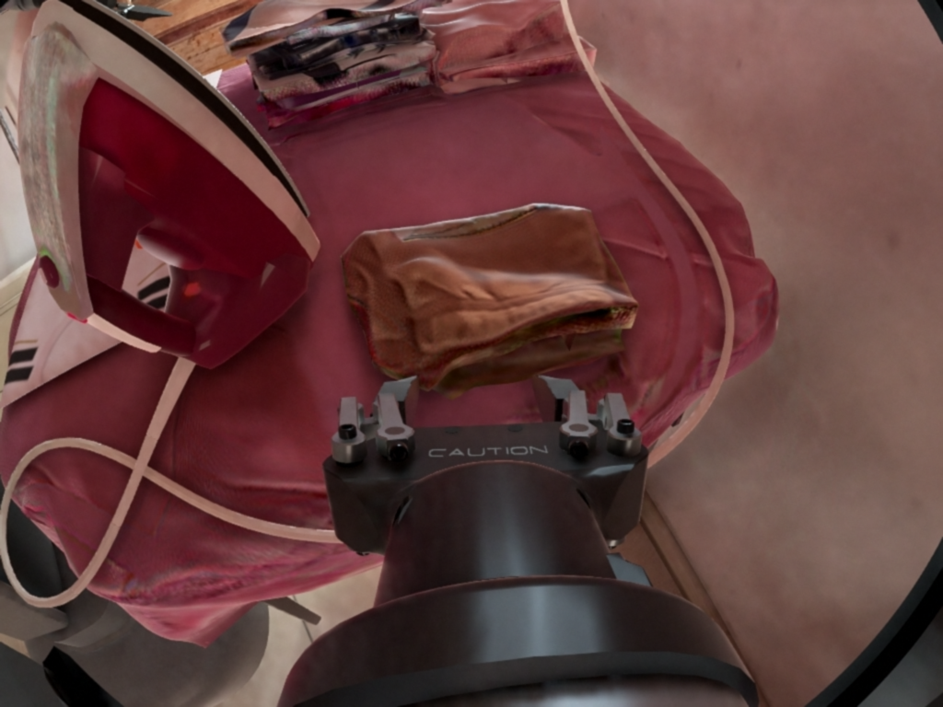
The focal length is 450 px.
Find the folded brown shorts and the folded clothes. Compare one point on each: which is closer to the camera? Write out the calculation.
Folded brown shorts: pixel (516, 300), depth ≈ 24.6 cm
Folded clothes: pixel (258, 64), depth ≈ 34.7 cm
Comparison: 24.6 < 34.7
Closer: folded brown shorts
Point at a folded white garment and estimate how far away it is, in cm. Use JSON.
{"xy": [331, 32], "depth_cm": 35.1}
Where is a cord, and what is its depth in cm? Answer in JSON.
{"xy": [180, 366], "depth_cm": 22.4}
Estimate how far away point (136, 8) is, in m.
0.307
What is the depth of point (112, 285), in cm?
15.5
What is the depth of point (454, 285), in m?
0.249
